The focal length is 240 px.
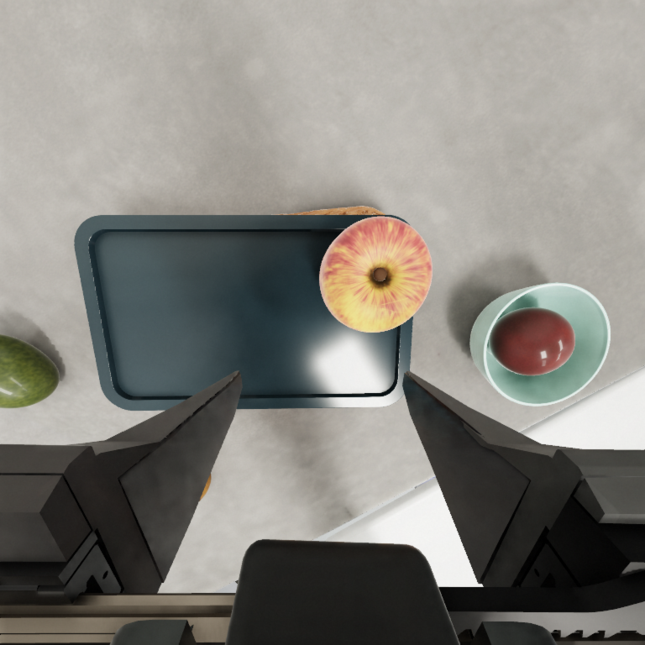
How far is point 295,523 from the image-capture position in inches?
13.02

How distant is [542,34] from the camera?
0.774ft

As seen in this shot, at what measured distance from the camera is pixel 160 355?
0.21m

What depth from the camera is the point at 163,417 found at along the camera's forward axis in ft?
0.28

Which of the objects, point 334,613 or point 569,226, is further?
point 569,226

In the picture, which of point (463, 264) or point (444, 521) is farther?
point (444, 521)

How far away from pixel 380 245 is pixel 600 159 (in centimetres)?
31.7

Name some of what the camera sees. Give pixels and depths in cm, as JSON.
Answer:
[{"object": "dark red fruit", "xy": [534, 342], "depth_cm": 22.1}]

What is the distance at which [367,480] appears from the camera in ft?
1.05

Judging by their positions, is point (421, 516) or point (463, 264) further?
point (421, 516)

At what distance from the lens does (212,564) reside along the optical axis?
340mm

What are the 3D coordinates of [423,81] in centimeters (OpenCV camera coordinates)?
(10.0, -23.9, 24.1)

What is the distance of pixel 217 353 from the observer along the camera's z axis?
0.21 m

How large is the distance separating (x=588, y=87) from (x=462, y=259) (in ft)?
0.66

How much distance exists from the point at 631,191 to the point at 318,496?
509mm

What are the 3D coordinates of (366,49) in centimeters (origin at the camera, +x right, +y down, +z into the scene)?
(4.3, -26.4, 23.5)

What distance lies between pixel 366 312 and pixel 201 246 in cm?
14.7

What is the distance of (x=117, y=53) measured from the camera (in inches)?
9.12
